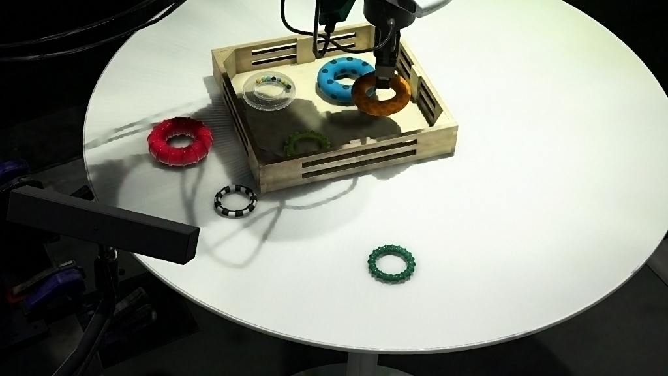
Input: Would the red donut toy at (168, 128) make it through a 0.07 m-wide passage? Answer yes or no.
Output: no
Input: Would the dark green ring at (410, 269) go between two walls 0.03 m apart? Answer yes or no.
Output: no
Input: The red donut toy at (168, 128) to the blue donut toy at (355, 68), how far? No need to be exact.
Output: 0.3 m
